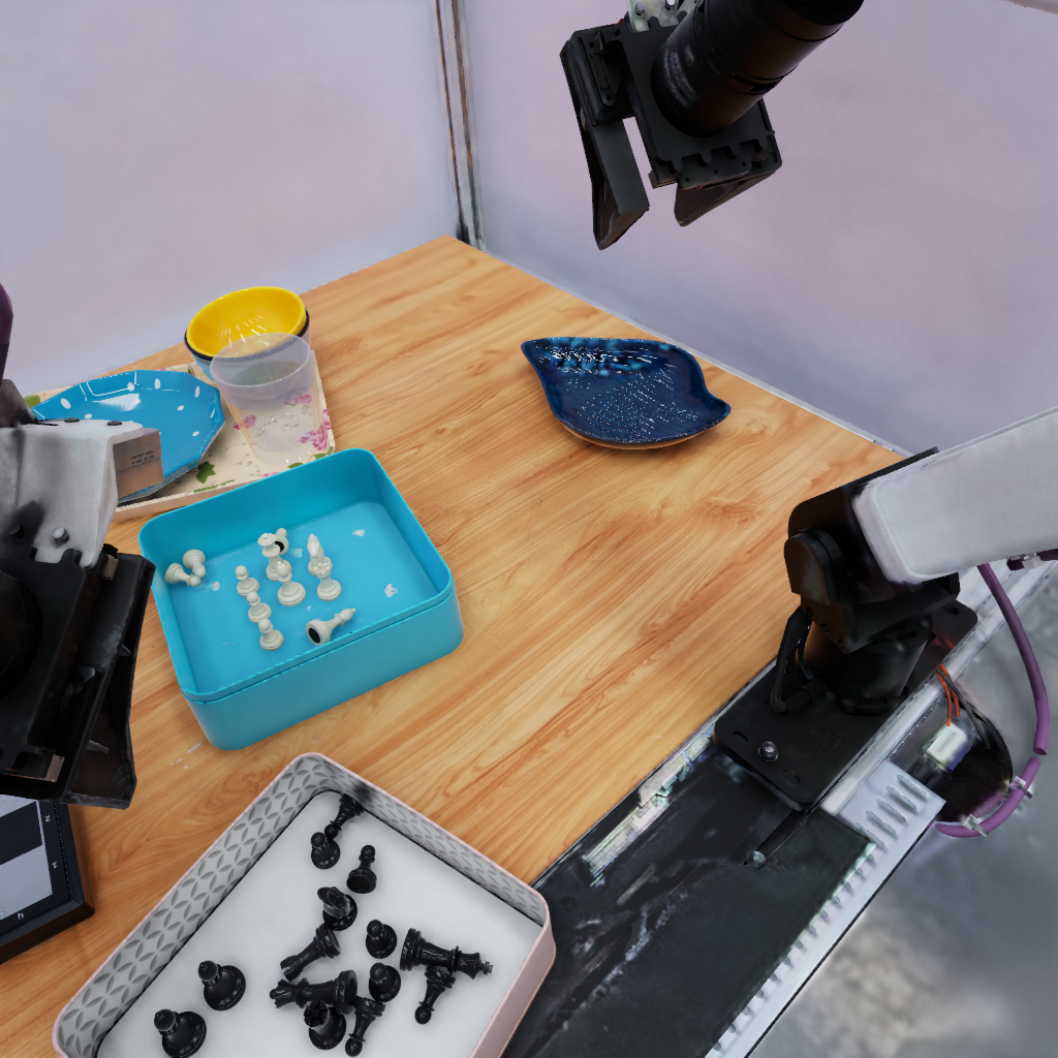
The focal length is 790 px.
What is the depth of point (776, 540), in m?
0.62
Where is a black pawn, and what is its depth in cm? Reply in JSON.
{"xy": [371, 1007], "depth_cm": 38.3}
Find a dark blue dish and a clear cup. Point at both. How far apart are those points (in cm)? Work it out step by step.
Dark blue dish: at (644, 407), depth ~ 74.5 cm
Clear cup: at (267, 378), depth ~ 72.1 cm
Difference in the image plane ~ 34.7 cm
Depth difference = 74.5 - 72.1 = 2.4 cm
Distance = sqrt(difference in the image plane**2 + depth difference**2) = sqrt(34.7**2 + 2.4**2) = 34.8 cm
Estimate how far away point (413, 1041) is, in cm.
38.5
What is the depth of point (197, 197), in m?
0.86
